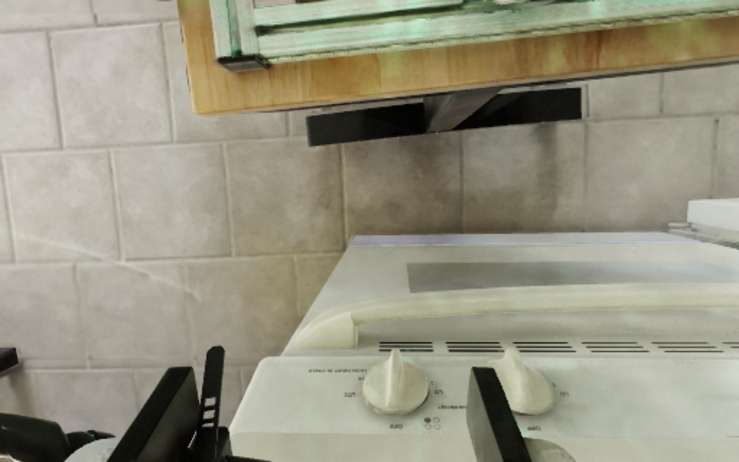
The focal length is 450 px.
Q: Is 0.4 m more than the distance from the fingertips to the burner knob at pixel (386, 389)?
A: yes
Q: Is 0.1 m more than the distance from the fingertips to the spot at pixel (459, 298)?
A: no
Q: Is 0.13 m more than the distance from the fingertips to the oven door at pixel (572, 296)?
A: no
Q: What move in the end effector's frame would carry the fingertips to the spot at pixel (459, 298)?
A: 0.091 m right, 0.098 m down, 0.221 m forward
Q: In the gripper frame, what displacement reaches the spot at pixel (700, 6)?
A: 0.275 m right, 0.138 m up, 0.269 m forward
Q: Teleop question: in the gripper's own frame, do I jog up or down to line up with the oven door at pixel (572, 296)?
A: down
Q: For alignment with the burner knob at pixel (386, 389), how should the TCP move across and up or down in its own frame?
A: 0.024 m right, 0.125 m down
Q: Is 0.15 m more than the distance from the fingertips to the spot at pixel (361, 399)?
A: no
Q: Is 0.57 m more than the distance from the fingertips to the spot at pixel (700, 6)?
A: yes
